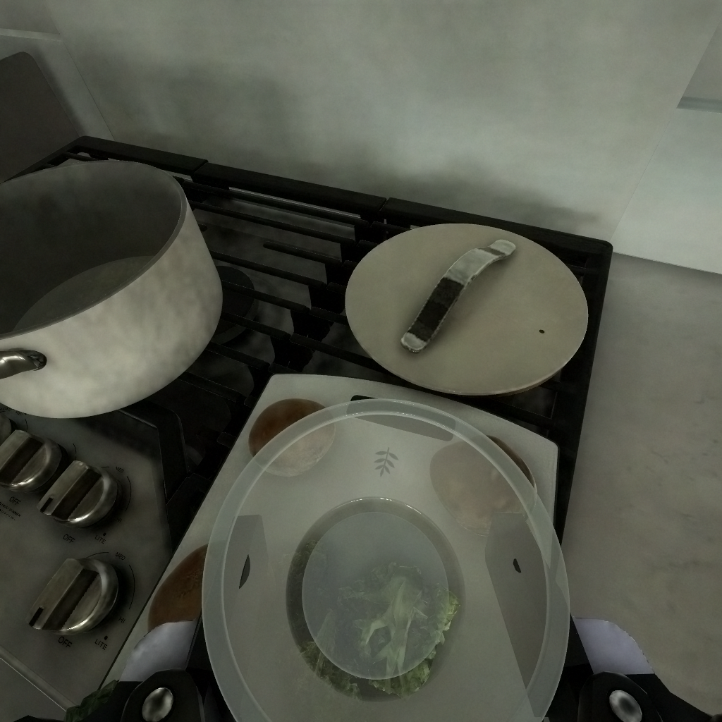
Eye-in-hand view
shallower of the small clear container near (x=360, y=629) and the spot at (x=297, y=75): The small clear container near (x=360, y=629)
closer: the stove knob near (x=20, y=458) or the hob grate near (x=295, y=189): The stove knob
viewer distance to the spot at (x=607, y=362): 38.1cm
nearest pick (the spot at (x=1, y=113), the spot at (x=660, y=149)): The spot at (x=660, y=149)
